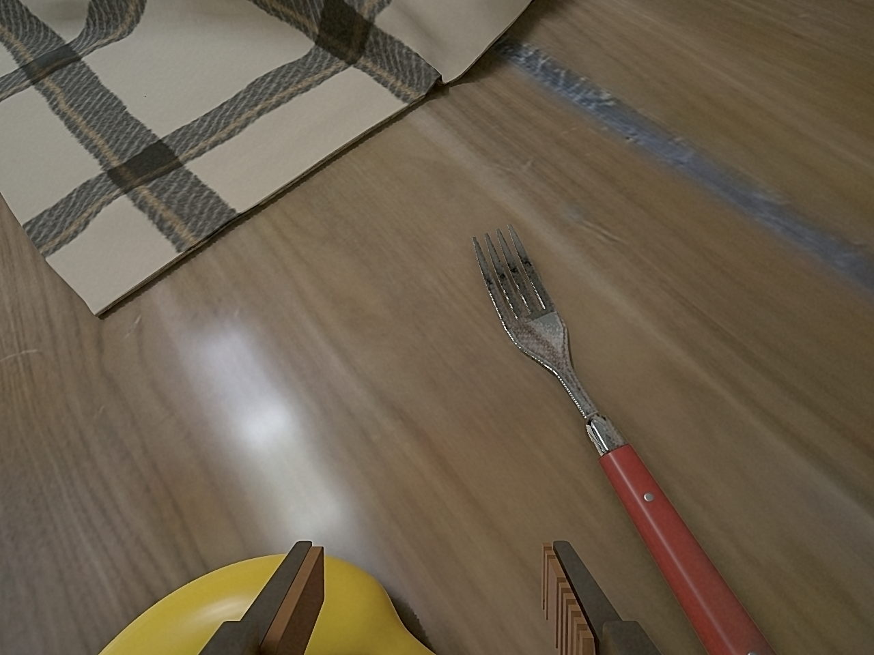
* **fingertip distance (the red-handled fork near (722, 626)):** 9 centimetres
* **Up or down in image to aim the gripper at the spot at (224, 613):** Down
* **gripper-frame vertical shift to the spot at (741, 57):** 21 centimetres up
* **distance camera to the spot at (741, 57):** 30 centimetres
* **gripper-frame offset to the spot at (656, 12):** 14 centimetres right, 25 centimetres up, 22 centimetres forward
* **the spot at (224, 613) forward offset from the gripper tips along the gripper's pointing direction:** 2 centimetres
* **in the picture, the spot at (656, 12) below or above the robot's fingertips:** Above
